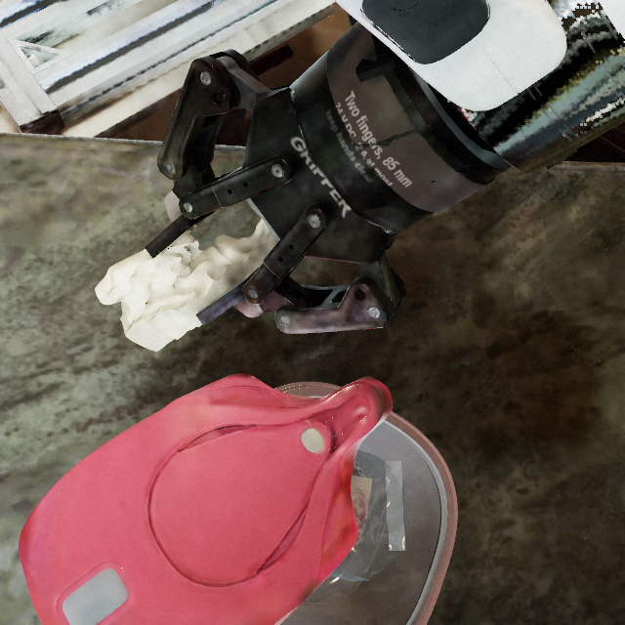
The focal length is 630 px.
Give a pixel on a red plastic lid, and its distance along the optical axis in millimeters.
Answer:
[243, 533], 340 millimeters

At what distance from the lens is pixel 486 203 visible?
544mm

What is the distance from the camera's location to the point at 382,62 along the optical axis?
20.4 cm

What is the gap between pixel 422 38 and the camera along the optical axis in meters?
0.170

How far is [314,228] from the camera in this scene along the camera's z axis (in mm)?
265

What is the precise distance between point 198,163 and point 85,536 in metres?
0.210

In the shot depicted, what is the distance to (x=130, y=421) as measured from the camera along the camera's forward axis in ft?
1.496

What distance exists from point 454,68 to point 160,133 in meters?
1.392

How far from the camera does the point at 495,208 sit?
54.4cm

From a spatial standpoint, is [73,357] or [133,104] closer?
[73,357]

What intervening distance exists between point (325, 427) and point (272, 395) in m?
0.037

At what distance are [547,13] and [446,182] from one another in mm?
65

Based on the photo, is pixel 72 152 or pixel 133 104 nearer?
pixel 72 152

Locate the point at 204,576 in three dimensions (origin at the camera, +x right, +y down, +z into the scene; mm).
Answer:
(-57, 140, 336)

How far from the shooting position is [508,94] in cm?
18.2

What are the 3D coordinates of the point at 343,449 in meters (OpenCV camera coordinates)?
(0.017, 0.076, 0.349)

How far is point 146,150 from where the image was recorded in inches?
19.62

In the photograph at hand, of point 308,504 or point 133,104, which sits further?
point 133,104
